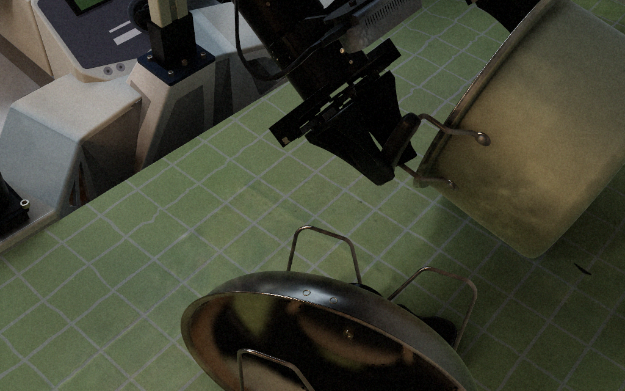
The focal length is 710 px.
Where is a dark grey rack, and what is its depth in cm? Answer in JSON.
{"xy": [441, 328], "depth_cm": 62.3}
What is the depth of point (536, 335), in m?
0.631
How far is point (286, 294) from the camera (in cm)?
40.6
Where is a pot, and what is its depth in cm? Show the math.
Pixel: (557, 84)
Edges: (456, 206), (612, 27)
Size in the image = √((612 − 456)² + (206 − 27)²) = 237 px
True size ≈ 19.4 cm
Distance from the camera = focal length × true size / size in the image = 710 × 19.4 / 237 = 58.1 cm
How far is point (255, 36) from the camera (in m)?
0.997
